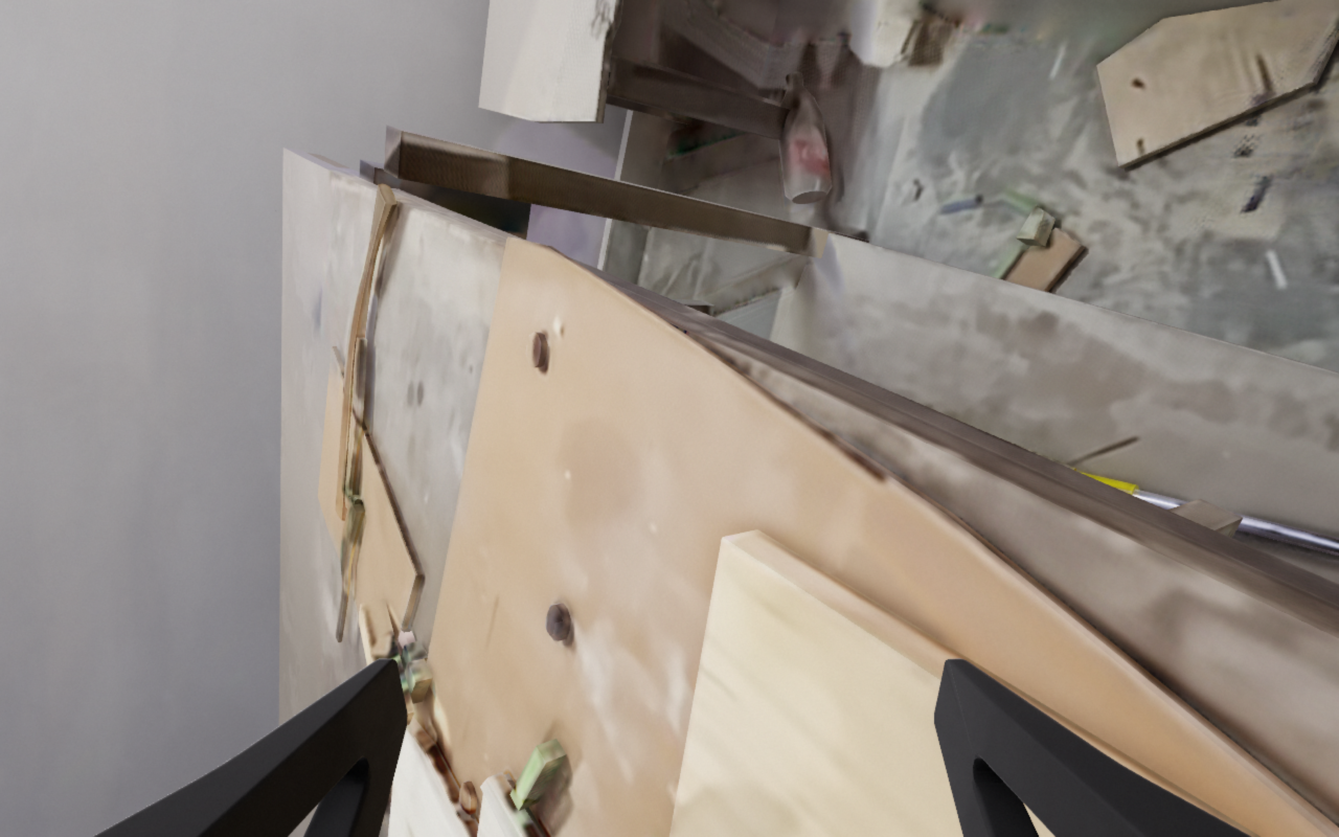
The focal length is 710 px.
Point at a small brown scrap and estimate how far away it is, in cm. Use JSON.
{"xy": [1035, 263], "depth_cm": 87.2}
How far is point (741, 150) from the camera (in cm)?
128.0
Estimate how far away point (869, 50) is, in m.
1.06
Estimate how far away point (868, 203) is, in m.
1.07
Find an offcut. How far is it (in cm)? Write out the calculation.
Location: (1209, 66)
Edges: (1197, 12), (1242, 116)
Size in the image = √((1242 − 1197)² + (116 − 12)²) = 113 px
Real size ≈ 12.2 cm
Depth = focal length × real size / size in the image = 710 × 12.2 / 113 = 76.7 cm
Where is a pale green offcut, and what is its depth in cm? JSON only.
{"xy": [538, 772], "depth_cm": 36.9}
